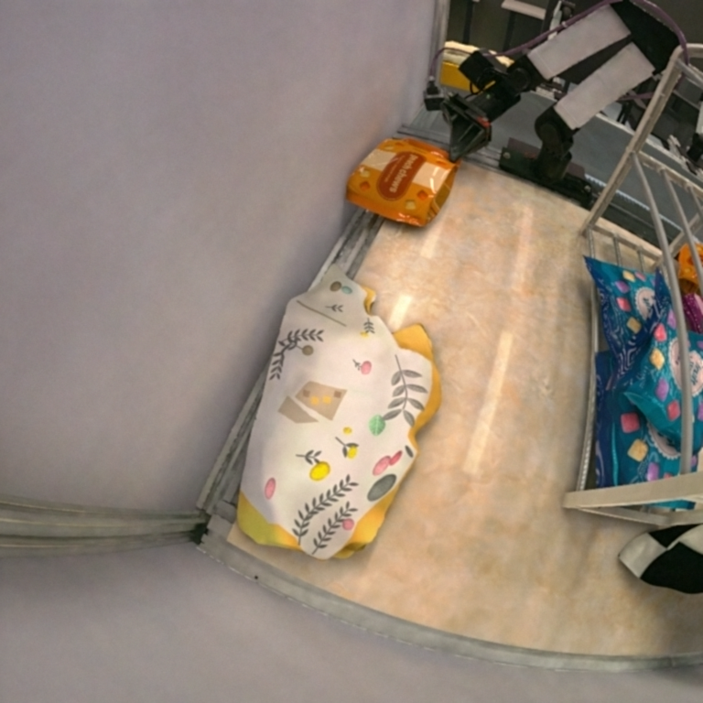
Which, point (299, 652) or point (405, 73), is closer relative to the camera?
point (299, 652)

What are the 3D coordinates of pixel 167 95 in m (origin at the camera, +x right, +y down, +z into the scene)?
(-0.116, -0.161, 0.158)

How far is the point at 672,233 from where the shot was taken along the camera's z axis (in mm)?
506

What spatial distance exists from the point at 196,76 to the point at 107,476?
0.314m

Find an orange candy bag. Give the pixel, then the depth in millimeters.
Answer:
(414,187), 480 millimeters

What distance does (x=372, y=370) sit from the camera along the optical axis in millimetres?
388

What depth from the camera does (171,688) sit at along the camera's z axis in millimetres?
102

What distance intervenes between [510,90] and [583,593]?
75.2 cm

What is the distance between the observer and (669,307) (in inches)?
11.45

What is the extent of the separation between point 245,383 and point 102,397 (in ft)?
0.776

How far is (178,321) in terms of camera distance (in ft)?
0.893

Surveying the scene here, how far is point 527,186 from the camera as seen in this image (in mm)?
550

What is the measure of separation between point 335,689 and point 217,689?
9.0cm

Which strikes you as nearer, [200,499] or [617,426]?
[617,426]

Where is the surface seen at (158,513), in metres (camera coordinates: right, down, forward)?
(-0.204, 0.171, 0.306)

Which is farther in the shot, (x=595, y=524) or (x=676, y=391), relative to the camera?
(x=595, y=524)

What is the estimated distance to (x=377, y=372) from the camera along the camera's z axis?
1.272 feet

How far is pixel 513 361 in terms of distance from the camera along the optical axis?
16.26 inches
